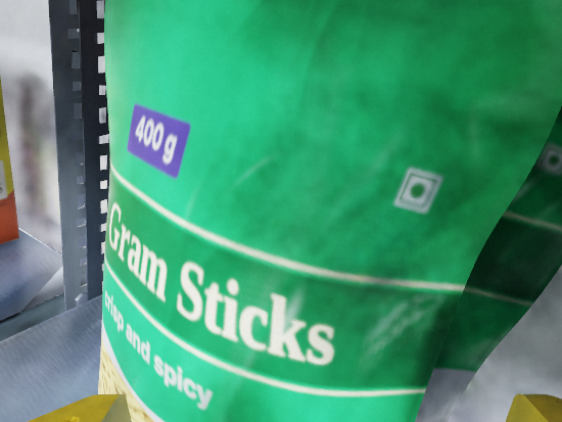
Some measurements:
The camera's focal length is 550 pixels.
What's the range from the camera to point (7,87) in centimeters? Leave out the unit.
59.6
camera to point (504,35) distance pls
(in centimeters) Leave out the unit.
12.4
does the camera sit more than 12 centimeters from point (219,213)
Yes.
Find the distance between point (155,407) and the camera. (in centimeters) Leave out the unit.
20.9
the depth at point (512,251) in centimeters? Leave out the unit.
22.8
